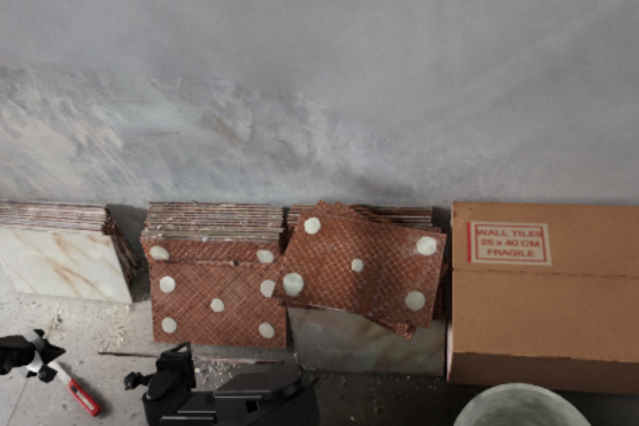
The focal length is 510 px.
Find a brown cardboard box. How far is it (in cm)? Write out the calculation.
Position in the image: (537, 297)
Edge pixels: (575, 391), (580, 204)
Size in pixels = √((580 − 575)² + (391 − 204)²) = 187 px
True size ≈ 47.4 cm
Distance = focal length × true size / size in pixels = 510 × 47.4 / 187 = 129.3 cm
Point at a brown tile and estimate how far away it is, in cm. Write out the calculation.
Position in the image: (239, 313)
Edge pixels: (216, 345), (219, 260)
Size in pixels = √((219 − 216)² + (345 − 260)²) = 85 px
True size ≈ 24.9 cm
Distance = focal length × true size / size in pixels = 510 × 24.9 / 85 = 149.4 cm
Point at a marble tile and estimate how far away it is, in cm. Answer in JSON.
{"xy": [67, 256], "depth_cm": 150.3}
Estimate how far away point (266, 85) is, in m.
1.07
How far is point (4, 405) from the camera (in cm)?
142.3
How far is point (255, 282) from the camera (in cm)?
143.8
